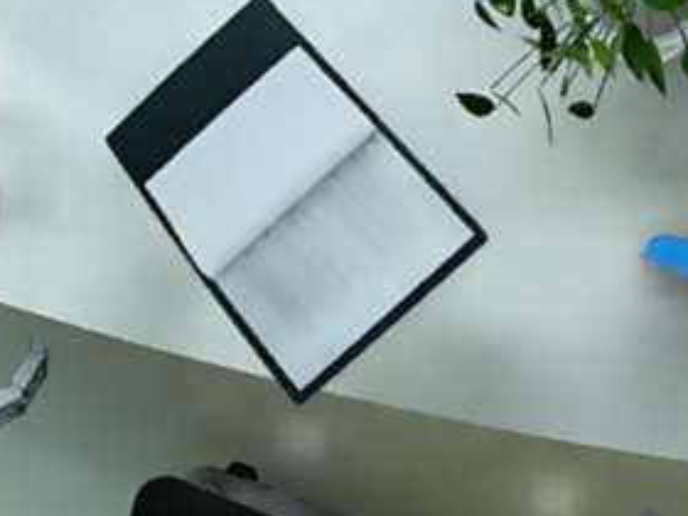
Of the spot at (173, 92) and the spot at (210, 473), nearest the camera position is the spot at (173, 92).
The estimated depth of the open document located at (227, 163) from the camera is 1051 millimeters.
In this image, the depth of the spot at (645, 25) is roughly 811 millimeters.
